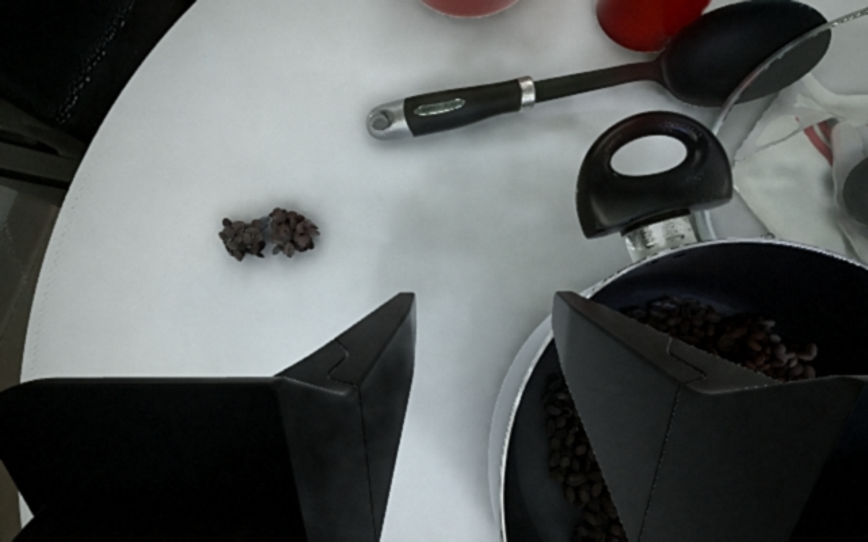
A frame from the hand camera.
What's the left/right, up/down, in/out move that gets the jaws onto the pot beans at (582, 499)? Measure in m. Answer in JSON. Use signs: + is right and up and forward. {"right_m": 0.081, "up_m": -0.189, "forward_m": 0.094}
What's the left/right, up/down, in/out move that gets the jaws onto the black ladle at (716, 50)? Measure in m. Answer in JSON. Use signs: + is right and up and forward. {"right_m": 0.205, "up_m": 0.081, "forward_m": 0.281}
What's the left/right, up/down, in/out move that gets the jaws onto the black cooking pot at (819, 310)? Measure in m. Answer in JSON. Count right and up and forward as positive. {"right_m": 0.212, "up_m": -0.067, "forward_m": 0.125}
